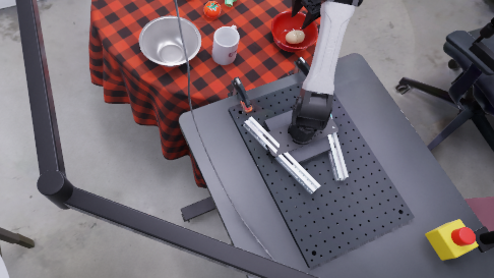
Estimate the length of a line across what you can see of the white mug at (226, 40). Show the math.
Physical size: about 12.2 cm
Opposite edges: (223, 64), (228, 26)
Apparent size = sqrt((228 - 223)^2 + (64 - 26)^2) = 38 px
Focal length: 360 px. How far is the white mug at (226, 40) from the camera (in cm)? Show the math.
Distance from the camera = focal length * physical size / apparent size = 360 * 12.2 / 38 = 115.6 cm
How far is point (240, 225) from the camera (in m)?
0.89
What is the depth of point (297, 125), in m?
0.89
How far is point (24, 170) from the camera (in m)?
1.82
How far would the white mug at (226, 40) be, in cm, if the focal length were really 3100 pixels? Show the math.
Distance from the camera = focal length * physical size / apparent size = 3100 * 12.2 / 38 = 995.3 cm
